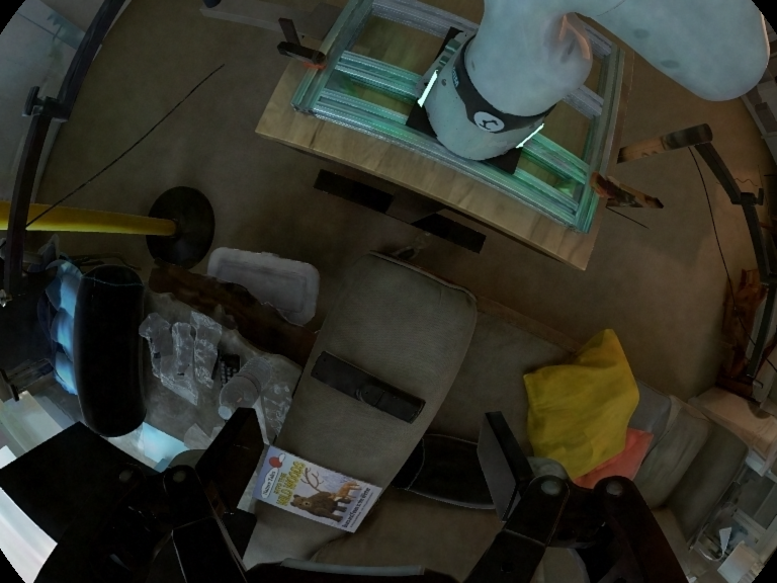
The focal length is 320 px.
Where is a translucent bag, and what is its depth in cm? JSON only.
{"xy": [156, 336], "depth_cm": 56.5}
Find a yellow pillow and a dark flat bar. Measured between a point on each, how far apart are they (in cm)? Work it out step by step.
Yellow pillow: pixel (568, 394), depth ≈ 73.8 cm
Dark flat bar: pixel (338, 368), depth ≈ 49.1 cm
Difference in the image plane ≈ 58.1 cm
Depth difference = 73.8 - 49.1 = 24.7 cm
Total distance = sqrt(difference in the image plane^2 + depth difference^2) = sqrt(58.1^2 + 24.7^2) = 63.1 cm
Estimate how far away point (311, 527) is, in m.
0.544
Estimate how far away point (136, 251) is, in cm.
112.1
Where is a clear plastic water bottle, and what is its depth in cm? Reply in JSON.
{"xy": [239, 388], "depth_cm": 49.1}
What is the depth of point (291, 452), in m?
0.541
